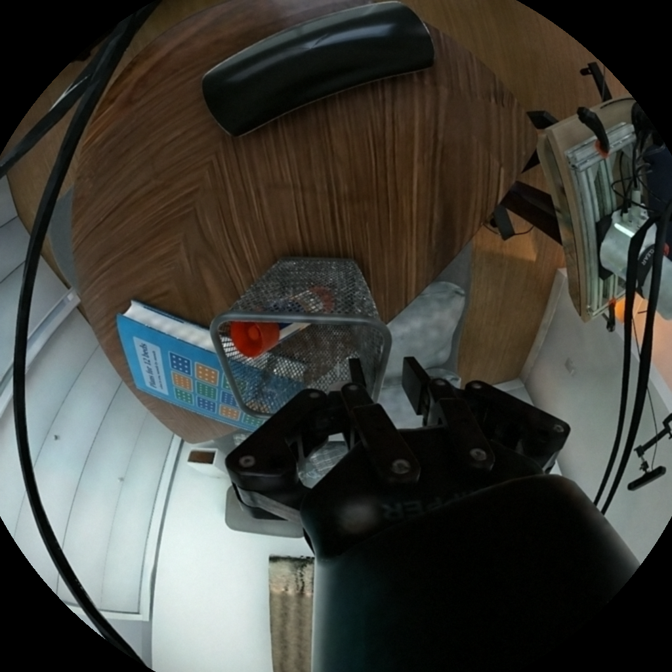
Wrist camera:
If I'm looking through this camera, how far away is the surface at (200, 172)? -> 16.6 centimeters
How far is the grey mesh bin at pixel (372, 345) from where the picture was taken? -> 17.0 centimeters
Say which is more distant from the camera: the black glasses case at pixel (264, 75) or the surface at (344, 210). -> The surface at (344, 210)
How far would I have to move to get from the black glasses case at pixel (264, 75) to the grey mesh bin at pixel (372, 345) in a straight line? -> 18.9 centimeters
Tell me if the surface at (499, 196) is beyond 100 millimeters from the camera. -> Yes
